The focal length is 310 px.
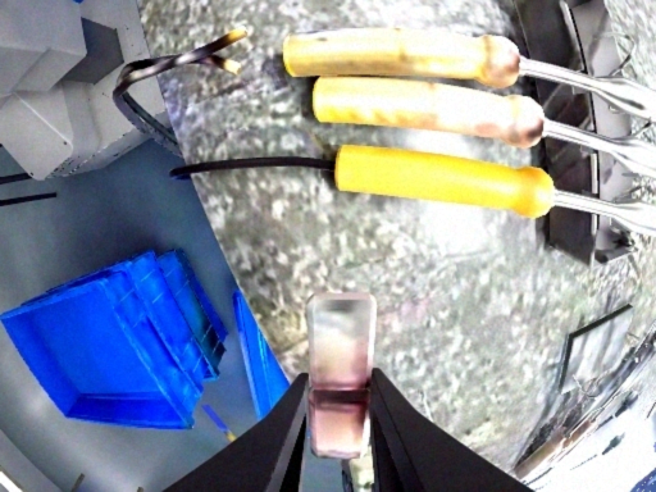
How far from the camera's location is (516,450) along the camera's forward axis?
0.296 metres

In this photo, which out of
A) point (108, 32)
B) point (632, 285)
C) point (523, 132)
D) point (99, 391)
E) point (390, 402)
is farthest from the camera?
point (99, 391)

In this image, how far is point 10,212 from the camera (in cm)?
96.7

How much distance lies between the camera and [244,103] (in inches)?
6.86

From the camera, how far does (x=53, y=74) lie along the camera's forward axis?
1.338 ft

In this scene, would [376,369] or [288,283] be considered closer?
[376,369]

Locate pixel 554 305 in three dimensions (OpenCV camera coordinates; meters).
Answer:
(0.199, 0.052, 0.220)

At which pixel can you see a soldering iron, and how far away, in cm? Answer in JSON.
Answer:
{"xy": [514, 126], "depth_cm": 13.3}

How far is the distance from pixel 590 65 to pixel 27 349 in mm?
1365

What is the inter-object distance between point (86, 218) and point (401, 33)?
1313 millimetres

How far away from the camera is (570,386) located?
0.246 meters

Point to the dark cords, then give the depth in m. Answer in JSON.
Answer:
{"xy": [123, 85], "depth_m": 0.132}

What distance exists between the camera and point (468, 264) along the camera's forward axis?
0.208m

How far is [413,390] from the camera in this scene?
0.248m

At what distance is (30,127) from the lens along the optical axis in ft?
1.542

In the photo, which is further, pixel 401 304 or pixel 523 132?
pixel 401 304

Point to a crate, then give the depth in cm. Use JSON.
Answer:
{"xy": [165, 313], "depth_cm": 70.2}

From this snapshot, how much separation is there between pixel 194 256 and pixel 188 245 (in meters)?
0.045

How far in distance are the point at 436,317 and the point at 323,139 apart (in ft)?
0.498

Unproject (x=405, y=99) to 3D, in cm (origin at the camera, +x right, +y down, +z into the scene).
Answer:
(3.9, -7.3, 14.0)

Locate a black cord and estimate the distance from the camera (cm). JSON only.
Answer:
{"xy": [274, 160], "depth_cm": 18.0}
